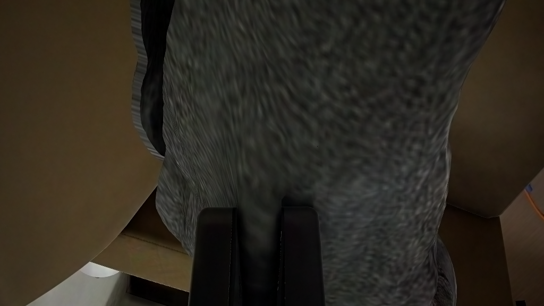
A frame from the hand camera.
Give me the depth of pixel (x=474, y=204). I need it in mm. From where the picture was taken, pixel (x=474, y=204) is about 811 millimeters away.
Who's farther from the camera here, pixel (x=514, y=295) or pixel (x=187, y=36)? Of pixel (x=514, y=295) and pixel (x=187, y=36), the one with the larger depth is pixel (x=514, y=295).
How far away from the viewer does pixel (x=429, y=196) sit in mm? In camera coordinates, pixel (x=429, y=196) has a depth of 98 millimeters.
Give the depth of pixel (x=444, y=272) relative to the camera. I need it in mm. Measured from the camera, pixel (x=444, y=272) is 187 millimeters away.
which of pixel (x=432, y=61) and pixel (x=64, y=188) does the camera see from farther away Comparing pixel (x=432, y=61) with pixel (x=64, y=188), the object at greater depth is pixel (x=64, y=188).
how far between pixel (x=514, y=295) and pixel (x=187, y=36)
I need it in mm. Pixel (x=187, y=36) lies at a distance from pixel (x=514, y=295) of about 1843 millimeters.
